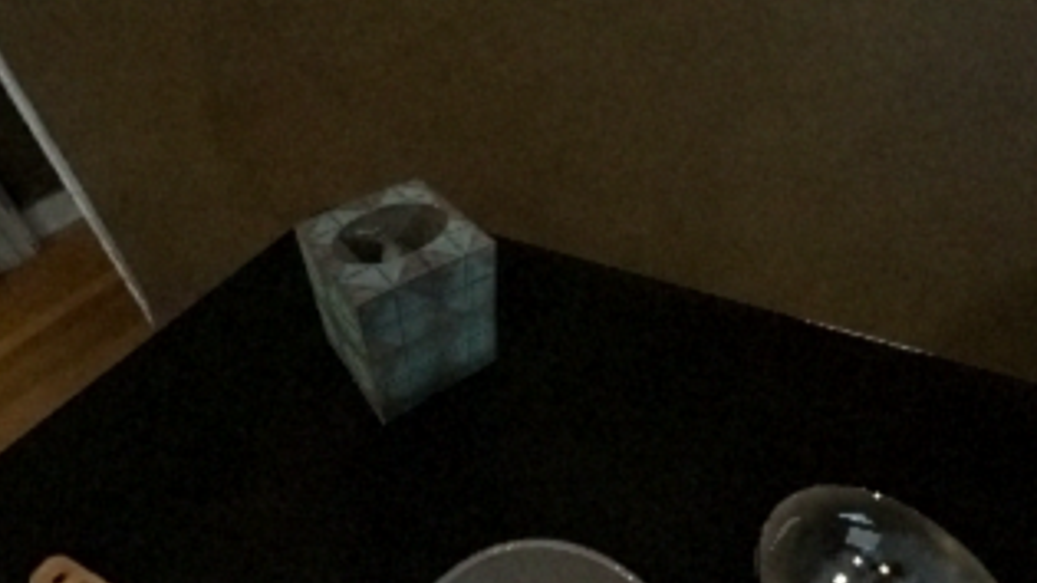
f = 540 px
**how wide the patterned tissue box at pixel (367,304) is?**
138 millimeters.

